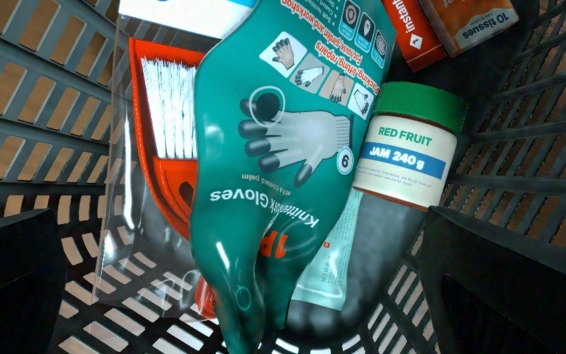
(1) For this photo, is the jar at pixel (388, 158) or the gray plastic basket at pixel (459, 76) closer to the camera?
Solution: the jar
(2) Nearer to camera: point (68, 107), or point (100, 63)?
Solution: point (100, 63)
(3) What's the distance between the jar at pixel (388, 158) and the gray plastic basket at pixel (459, 76), in centimetres?
Solution: about 11.8 centimeters
